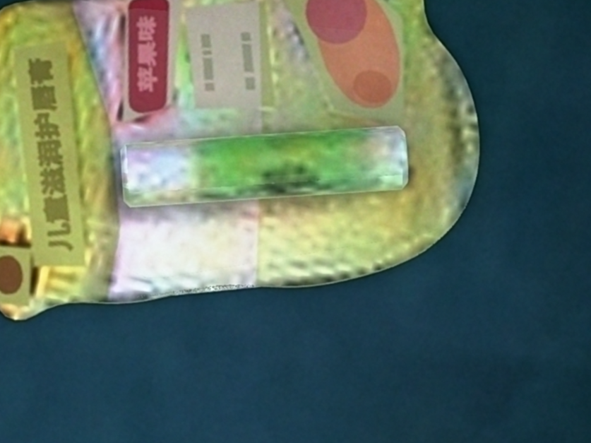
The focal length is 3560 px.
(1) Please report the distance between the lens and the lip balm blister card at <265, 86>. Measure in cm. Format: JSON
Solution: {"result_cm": 90}
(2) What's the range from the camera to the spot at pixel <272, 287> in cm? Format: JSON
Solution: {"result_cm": 90}
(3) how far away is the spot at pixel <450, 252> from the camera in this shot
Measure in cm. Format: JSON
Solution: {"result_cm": 90}
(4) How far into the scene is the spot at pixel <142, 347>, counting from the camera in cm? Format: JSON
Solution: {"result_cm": 89}
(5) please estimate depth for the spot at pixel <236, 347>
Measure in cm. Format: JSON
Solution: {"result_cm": 89}
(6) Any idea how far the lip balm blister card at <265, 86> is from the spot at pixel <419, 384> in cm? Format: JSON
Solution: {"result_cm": 9}
